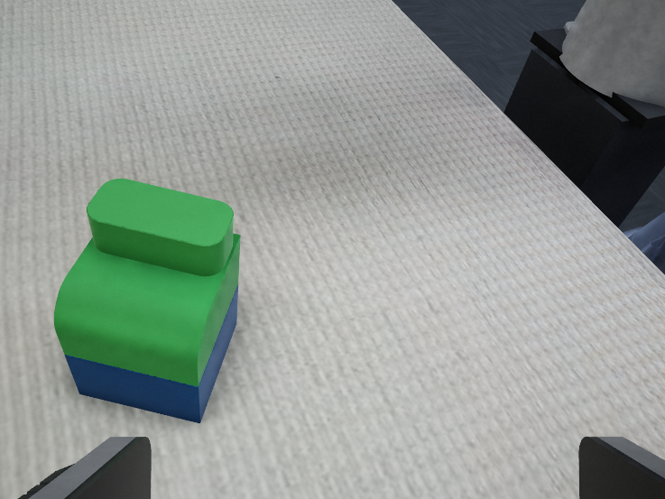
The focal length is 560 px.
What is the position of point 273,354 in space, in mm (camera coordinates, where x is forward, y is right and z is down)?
(311, -33, 58)

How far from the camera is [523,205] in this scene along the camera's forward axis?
43.2 centimetres

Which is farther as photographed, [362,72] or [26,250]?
[362,72]

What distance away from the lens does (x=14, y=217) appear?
1.143 ft

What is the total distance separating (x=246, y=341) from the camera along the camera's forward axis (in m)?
0.31

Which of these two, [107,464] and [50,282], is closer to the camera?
[107,464]

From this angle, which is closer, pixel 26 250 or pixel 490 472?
pixel 490 472

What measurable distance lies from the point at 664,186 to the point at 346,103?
5.335ft

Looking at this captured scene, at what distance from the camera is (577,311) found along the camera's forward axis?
1.203 feet

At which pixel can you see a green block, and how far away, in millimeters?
(122,317), 231 millimeters

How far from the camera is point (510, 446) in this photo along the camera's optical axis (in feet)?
0.97

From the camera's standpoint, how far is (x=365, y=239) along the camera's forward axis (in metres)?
0.38

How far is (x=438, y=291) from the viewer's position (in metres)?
0.36

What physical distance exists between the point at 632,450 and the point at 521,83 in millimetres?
617

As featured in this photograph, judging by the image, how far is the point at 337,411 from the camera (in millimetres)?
293

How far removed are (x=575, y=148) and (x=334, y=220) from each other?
0.35 metres

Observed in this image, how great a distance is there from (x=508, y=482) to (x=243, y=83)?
0.37 m

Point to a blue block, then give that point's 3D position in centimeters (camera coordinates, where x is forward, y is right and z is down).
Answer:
(146, 397), at (26.7, -8.9, 7.1)

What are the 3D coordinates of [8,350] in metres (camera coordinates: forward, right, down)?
(0.288, -0.168, 0.052)
